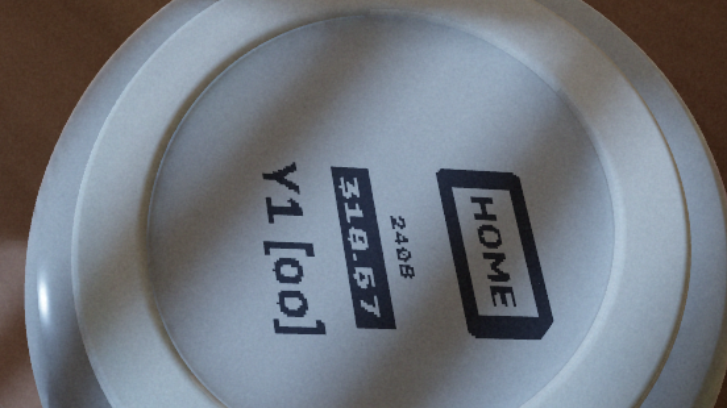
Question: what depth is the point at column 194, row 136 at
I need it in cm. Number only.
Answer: 10.5

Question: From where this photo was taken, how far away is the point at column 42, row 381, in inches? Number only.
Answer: 3.8

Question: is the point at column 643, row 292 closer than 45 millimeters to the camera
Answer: No.

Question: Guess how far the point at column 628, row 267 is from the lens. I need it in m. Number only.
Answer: 0.097

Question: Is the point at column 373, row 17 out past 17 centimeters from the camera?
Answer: No.

